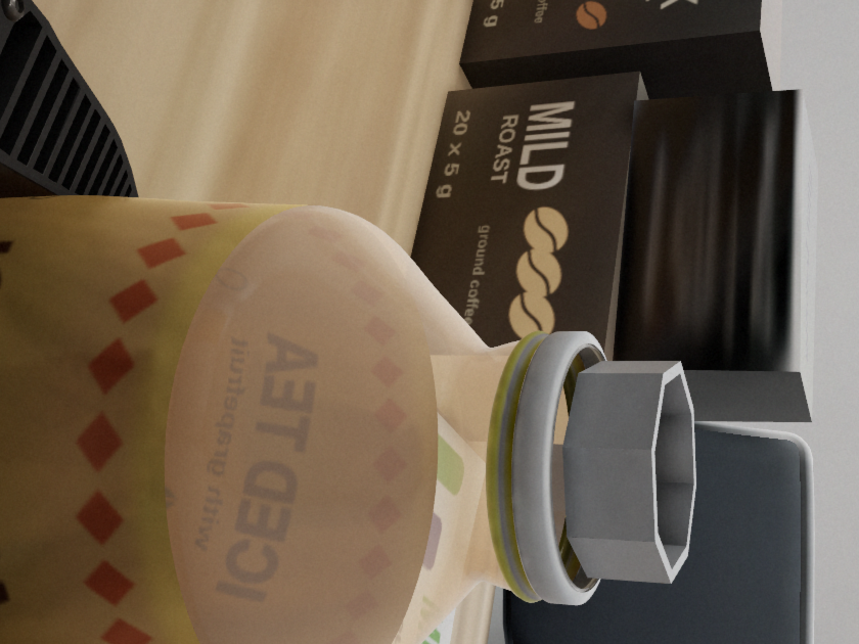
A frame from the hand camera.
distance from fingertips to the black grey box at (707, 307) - 29.5 cm
